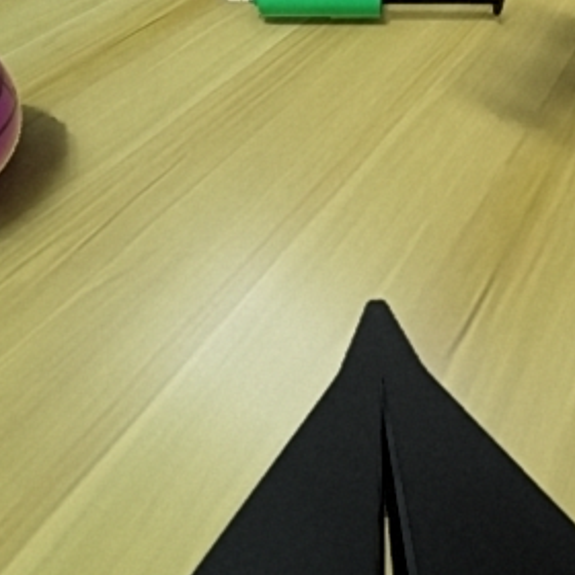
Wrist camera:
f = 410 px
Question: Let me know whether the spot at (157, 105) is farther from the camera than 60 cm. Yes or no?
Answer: No

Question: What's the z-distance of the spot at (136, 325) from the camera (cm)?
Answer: Around 26.2 cm.

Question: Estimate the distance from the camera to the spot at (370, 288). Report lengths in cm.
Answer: Around 23.7 cm.

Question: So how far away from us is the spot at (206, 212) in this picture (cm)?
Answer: That's 27.6 cm.

